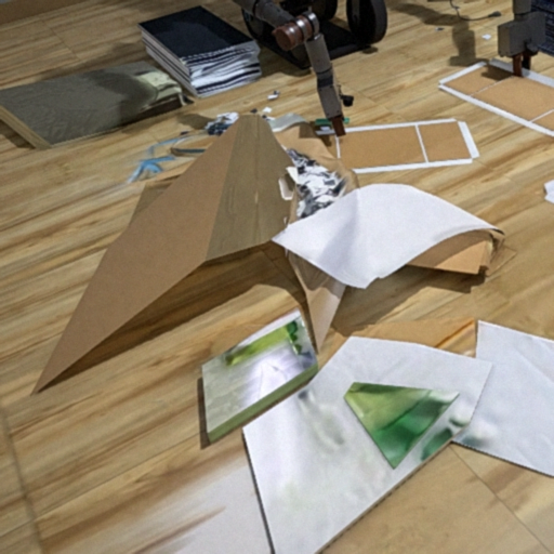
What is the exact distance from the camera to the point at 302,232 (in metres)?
1.34

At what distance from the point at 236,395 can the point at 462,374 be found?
15.04 inches

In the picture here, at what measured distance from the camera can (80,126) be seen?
6.338 ft

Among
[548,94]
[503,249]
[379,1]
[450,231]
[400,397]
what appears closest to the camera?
[400,397]

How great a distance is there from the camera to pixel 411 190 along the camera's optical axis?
4.687ft

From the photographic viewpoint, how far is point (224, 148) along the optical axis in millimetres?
1447

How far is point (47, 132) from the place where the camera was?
191.6 centimetres

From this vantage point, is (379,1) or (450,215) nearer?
(450,215)

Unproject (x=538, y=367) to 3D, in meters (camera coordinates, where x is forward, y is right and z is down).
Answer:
(1.106, 0.441, 0.153)

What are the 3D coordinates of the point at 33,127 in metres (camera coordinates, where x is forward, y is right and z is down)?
(1.918, -0.714, -0.439)

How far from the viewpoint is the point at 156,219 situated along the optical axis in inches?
56.39

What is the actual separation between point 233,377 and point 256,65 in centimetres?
130.2

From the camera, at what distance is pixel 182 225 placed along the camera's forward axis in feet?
4.39

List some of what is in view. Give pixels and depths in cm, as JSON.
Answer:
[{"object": "brown cardboard panels", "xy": [510, 103], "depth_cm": 180.7}, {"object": "white green rectangular block", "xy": [294, 358], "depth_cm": 114.9}, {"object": "green four-sided sheet", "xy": [399, 412], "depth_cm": 105.2}, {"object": "grey-brown rectangular slab", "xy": [137, 88], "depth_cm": 201.0}]

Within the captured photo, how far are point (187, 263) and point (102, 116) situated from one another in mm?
906

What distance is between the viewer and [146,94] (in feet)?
6.47

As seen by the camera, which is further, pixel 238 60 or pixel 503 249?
pixel 238 60

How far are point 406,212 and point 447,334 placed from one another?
27.5 cm
